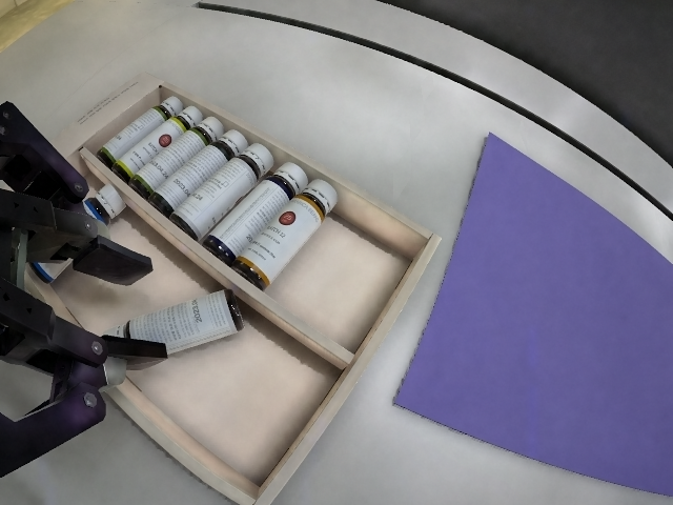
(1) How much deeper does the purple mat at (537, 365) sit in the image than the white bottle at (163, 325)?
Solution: 42 millimeters
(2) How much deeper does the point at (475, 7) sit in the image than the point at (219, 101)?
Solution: 130 millimeters
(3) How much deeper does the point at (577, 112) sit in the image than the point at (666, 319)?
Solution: 141 millimeters
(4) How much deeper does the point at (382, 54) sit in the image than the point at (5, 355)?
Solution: 270 millimeters
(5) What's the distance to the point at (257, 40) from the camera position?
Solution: 330 millimeters
